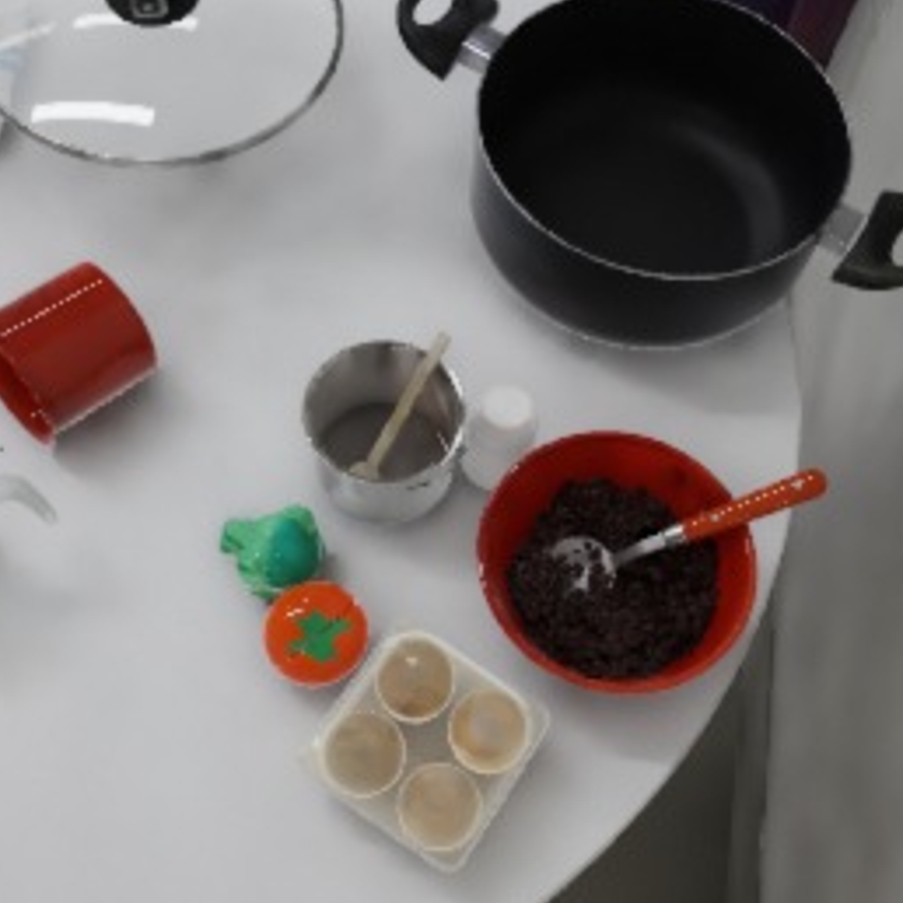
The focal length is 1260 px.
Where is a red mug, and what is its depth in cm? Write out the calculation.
Position in the image: (57, 341)
Edges: (23, 294), (103, 402)
Span in the image = √((103 − 23)² + (402 − 294)²) = 134 px
Physical span ≈ 7.7 cm
Depth = focal length × physical span / span in the image = 1260 × 7.7 / 134 = 72.4 cm
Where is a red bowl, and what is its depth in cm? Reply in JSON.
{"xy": [684, 495], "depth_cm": 76.2}
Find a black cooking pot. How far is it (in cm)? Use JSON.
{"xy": [670, 124], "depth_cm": 93.5}
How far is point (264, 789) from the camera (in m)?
0.699
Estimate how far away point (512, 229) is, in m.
0.783
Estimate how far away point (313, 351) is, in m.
0.829
